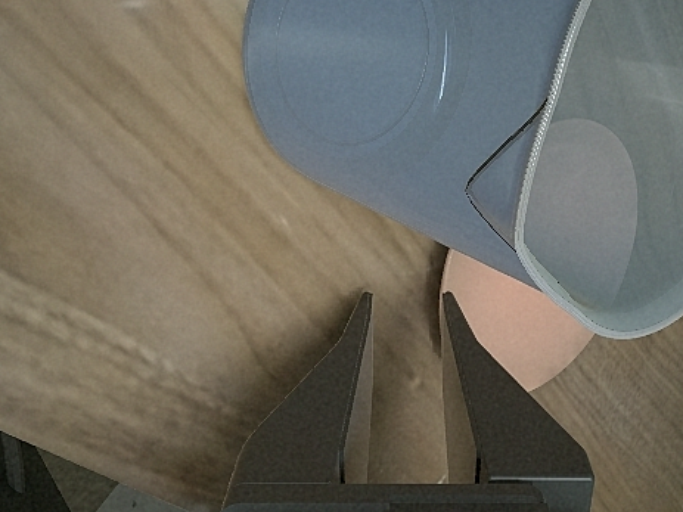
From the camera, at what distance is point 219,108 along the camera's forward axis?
0.552 feet

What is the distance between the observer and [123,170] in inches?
6.31

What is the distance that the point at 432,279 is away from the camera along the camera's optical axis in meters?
0.228

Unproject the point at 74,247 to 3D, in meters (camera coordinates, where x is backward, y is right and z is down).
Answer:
(-0.160, -0.057, -0.002)

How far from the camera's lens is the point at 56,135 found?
15.0cm

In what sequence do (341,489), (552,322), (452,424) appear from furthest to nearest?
1. (552,322)
2. (452,424)
3. (341,489)

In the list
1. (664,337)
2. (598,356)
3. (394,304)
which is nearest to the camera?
(394,304)

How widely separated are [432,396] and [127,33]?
15.3 cm

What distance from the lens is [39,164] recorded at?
0.493ft

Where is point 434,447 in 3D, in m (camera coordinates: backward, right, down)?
(-0.256, 0.034, 0.069)

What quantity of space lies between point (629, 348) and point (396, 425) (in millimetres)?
138

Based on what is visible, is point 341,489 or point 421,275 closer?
point 341,489

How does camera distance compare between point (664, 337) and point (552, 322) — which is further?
point (664, 337)

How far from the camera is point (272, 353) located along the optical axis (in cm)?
20.0

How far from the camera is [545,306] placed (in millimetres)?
261

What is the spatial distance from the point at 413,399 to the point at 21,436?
0.122m

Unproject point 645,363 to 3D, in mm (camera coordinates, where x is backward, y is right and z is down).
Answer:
(-333, 146, 52)

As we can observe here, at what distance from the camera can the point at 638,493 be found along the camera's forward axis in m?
0.376

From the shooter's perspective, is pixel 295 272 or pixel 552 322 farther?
pixel 552 322

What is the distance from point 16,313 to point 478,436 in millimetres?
100

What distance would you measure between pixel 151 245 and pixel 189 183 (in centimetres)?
1.7

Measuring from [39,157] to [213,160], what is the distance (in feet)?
0.123

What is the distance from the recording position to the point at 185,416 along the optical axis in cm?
19.0
